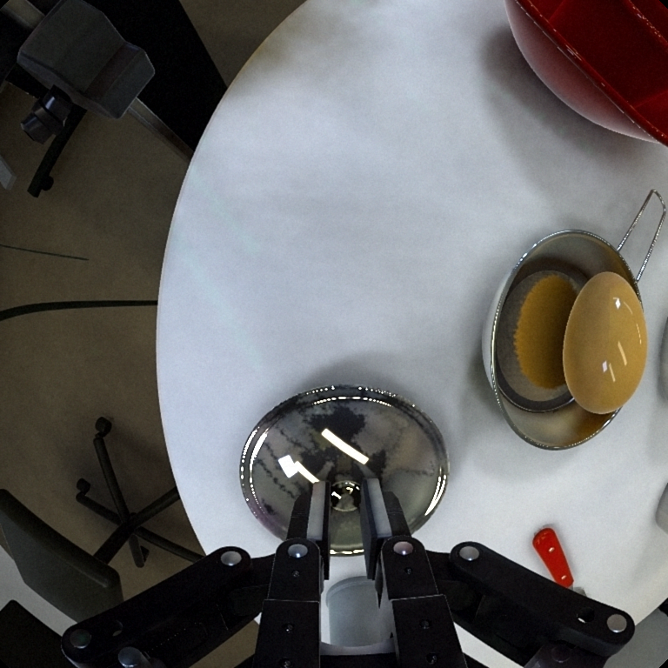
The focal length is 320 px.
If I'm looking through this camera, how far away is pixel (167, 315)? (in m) approximately 0.139 meters
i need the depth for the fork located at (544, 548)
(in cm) approximately 14.4 centimeters
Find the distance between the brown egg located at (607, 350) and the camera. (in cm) approximately 9.8 centimeters
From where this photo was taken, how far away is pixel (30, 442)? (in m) approximately 0.929 meters
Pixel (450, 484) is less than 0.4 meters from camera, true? yes
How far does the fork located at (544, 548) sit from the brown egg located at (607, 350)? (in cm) approximately 14.2 centimeters
